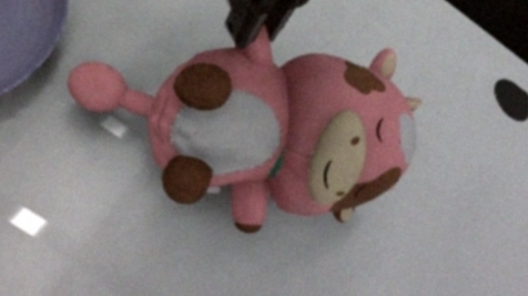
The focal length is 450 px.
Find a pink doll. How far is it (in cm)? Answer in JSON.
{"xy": [304, 138], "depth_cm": 28.5}
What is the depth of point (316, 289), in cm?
35.7
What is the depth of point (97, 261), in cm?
30.2
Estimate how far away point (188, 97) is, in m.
0.252
